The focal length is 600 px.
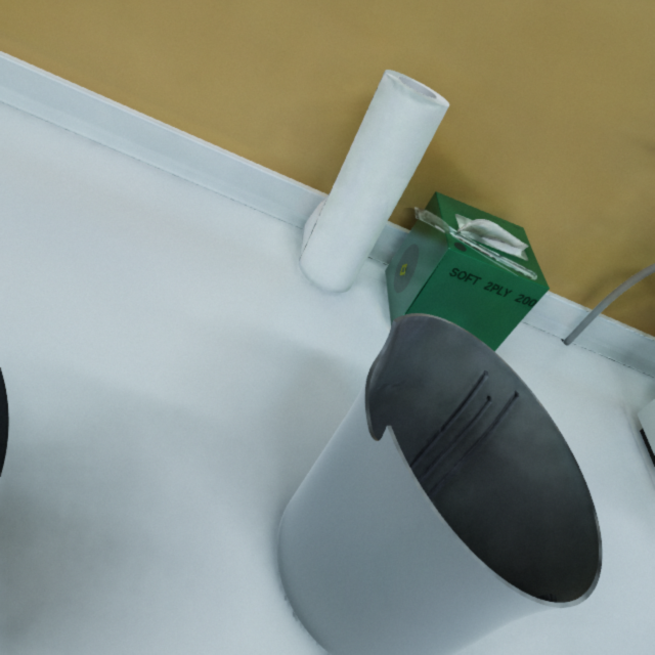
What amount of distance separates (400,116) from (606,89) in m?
0.25

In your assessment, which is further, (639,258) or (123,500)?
(639,258)

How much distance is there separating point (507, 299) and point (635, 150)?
0.743ft

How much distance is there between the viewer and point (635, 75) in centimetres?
59.1

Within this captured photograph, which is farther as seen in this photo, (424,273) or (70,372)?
(424,273)

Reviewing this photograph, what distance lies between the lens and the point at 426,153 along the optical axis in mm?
658

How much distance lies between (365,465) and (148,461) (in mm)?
180

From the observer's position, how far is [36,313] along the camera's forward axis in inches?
17.88

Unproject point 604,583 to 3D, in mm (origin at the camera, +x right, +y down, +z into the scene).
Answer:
(233, 215, 500)

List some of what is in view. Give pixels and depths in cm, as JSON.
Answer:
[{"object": "grey bin", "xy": [368, 565], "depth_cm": 30.8}, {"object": "white paper roll", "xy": [400, 119], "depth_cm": 50.9}]

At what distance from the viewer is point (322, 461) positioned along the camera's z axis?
35.8 centimetres

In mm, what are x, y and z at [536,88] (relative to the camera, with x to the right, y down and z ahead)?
(213, -243, 606)

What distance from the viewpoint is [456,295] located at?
1.936 feet

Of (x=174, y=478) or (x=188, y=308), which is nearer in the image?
(x=174, y=478)

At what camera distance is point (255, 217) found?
2.212 ft

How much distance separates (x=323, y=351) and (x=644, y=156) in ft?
1.35

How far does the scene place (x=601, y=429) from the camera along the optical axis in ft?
2.17

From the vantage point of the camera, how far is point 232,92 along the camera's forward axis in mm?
633
